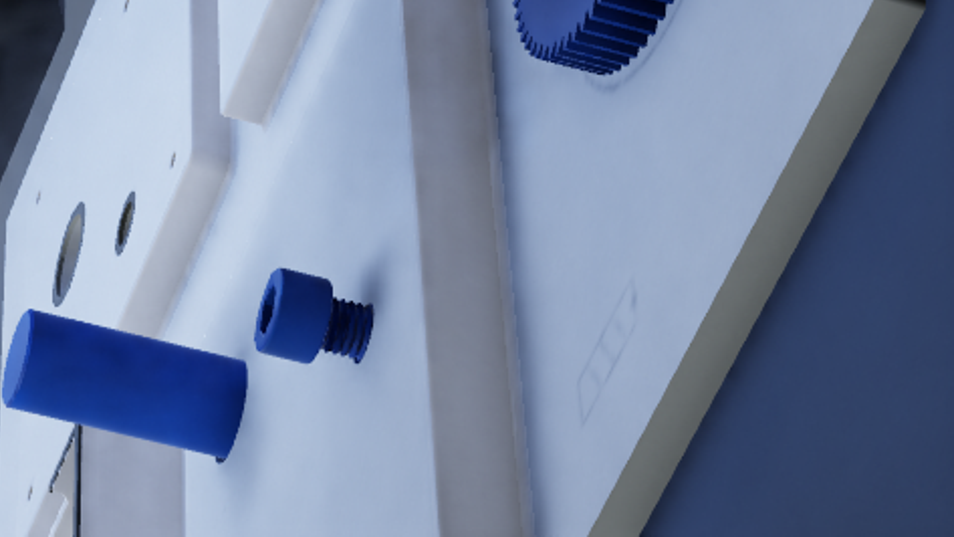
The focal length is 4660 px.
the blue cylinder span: 3.9 cm
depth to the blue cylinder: 74.3 cm
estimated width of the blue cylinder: 1.6 cm
